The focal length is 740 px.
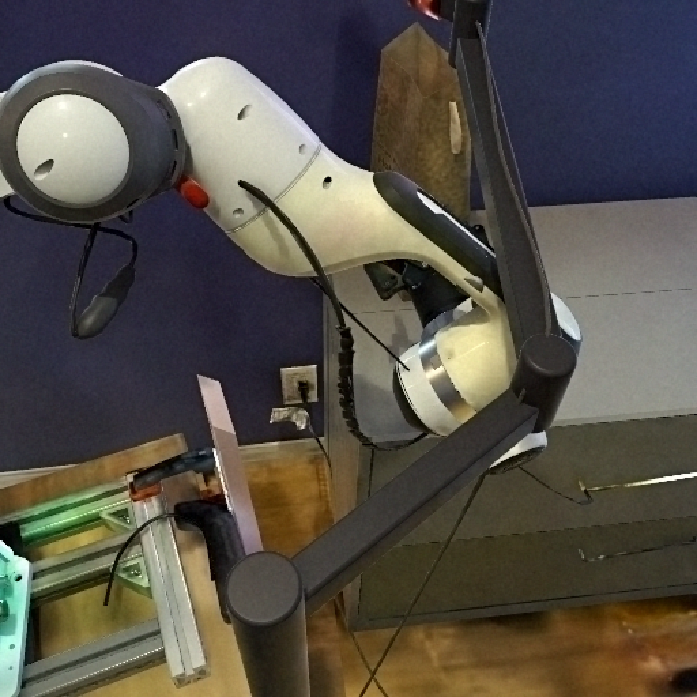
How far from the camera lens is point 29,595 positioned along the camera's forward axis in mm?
818

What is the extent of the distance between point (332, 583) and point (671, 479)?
3.330ft

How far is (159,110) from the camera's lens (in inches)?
19.97

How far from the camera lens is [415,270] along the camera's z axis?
0.872 meters

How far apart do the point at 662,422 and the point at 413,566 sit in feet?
1.796

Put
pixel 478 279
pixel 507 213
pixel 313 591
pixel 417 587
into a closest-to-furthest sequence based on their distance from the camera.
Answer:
1. pixel 313 591
2. pixel 507 213
3. pixel 478 279
4. pixel 417 587

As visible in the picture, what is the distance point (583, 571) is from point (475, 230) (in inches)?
35.97

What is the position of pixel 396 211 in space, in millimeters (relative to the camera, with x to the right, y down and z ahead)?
(39, -110, 591)

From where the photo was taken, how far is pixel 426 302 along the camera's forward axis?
83.4 cm

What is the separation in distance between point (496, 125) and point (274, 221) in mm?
184

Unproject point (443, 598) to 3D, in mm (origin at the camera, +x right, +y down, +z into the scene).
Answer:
(197, 519, 1535)

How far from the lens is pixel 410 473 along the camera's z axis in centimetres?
35.4

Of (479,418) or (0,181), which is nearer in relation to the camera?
(479,418)

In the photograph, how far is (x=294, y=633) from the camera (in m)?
0.310

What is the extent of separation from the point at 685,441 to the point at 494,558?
0.442m

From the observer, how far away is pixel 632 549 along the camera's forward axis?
4.750 feet

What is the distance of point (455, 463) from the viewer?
35.7 cm

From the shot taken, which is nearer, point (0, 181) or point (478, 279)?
point (0, 181)

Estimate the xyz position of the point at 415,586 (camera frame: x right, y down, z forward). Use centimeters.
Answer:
(13.4, 47.1, 146.4)

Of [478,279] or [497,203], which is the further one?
[478,279]

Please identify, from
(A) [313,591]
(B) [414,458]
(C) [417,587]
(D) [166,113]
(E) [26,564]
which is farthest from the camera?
(C) [417,587]

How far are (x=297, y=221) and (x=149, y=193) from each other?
0.116 metres

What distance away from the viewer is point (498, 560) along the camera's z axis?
141.2 cm
